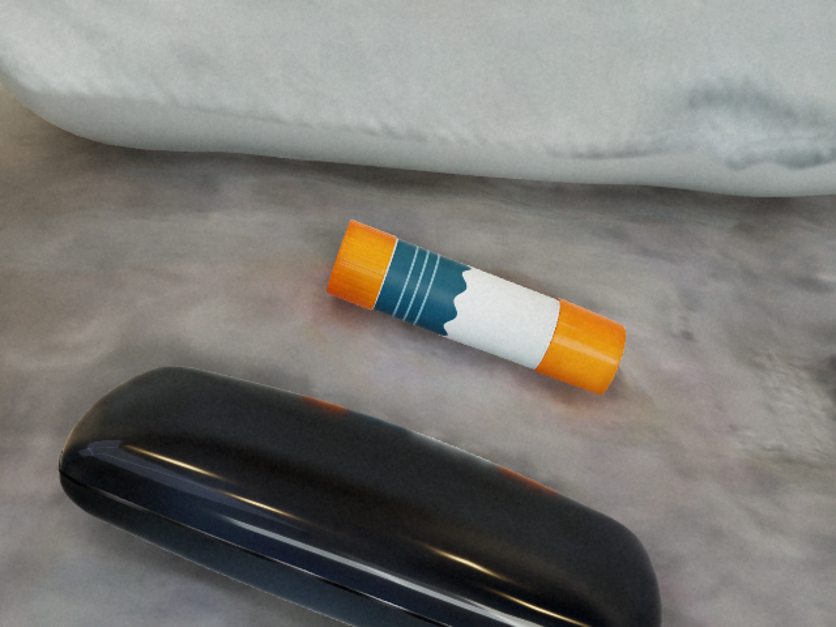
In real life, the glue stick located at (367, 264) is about 7.8 cm long.
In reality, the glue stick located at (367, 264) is 2.6 cm wide.
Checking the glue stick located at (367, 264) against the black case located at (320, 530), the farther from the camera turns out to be the glue stick.
